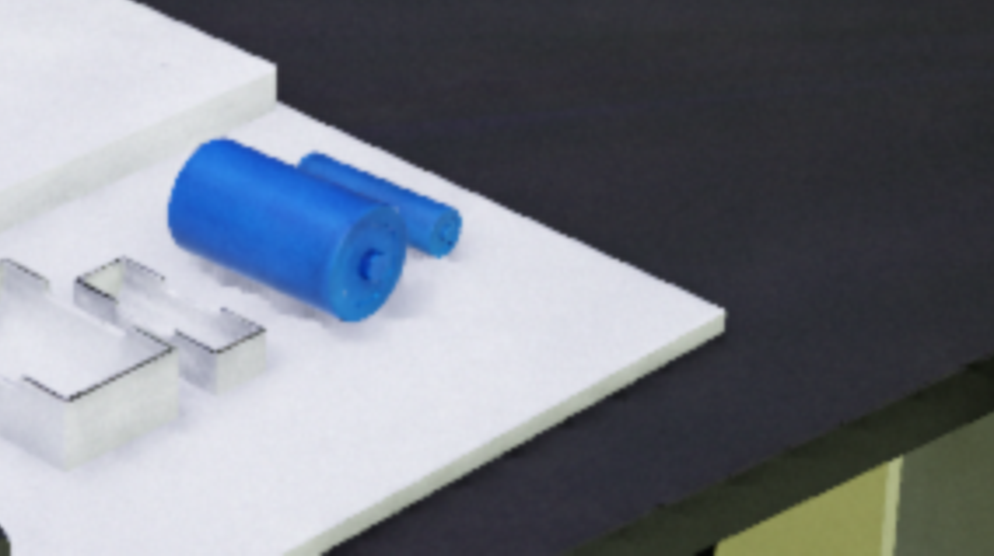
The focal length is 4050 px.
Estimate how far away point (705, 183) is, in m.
1.16
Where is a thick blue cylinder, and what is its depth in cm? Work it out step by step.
Pixel: (278, 215)
Opposite edges: (175, 181), (398, 276)
Span in the image = sqrt((398 - 175)^2 + (276 - 181)^2) = 242 px
Actual span: about 6.5 cm
Depth = focal length * actual span / span in the image = 4050 * 6.5 / 242 = 108.8 cm
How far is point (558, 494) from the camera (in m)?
1.01
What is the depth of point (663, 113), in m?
1.20
